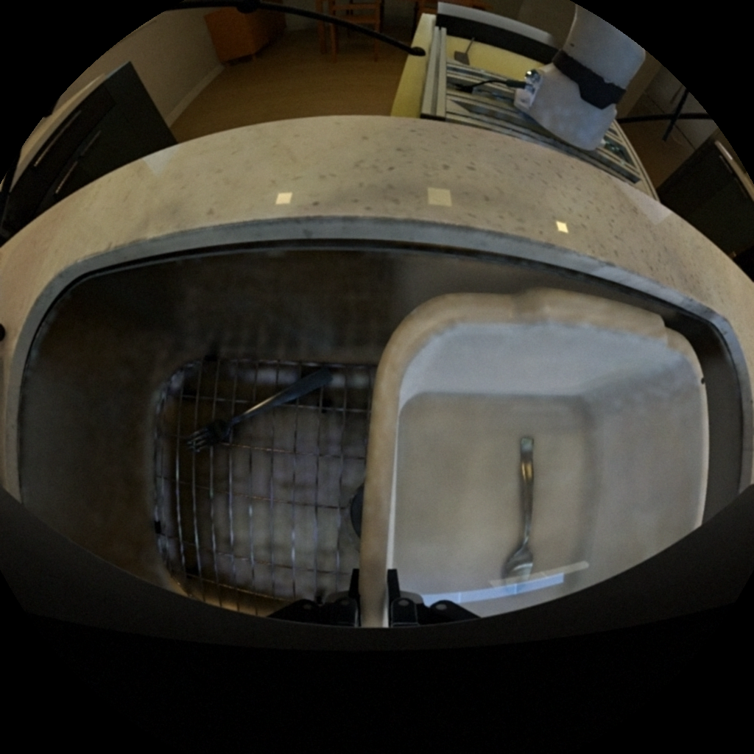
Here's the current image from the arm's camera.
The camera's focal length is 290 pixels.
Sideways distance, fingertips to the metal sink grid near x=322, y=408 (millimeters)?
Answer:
60 mm to the left
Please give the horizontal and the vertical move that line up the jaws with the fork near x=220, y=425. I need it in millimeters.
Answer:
182 mm to the left, 95 mm up
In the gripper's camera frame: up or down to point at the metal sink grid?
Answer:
up
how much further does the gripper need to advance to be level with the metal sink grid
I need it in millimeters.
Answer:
148 mm
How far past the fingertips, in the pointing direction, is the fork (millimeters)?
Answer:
136 mm
